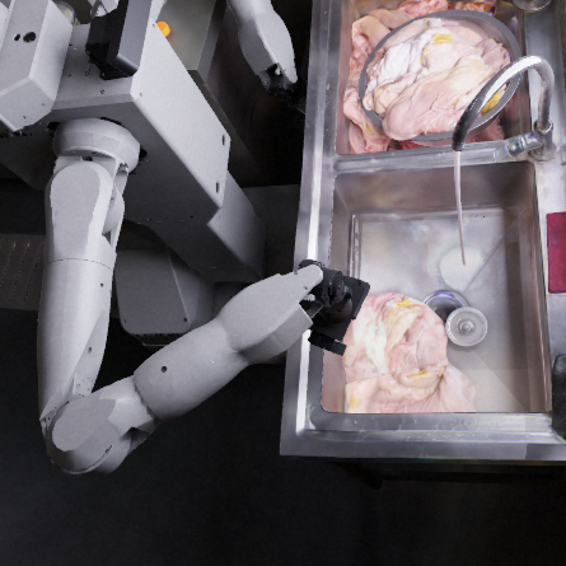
camera-to-spot at 229,234 distance (m):
1.82
camera-to-spot at 546,46 distance (m):
1.51
camera-to-spot at 317,445 distance (m):
1.35
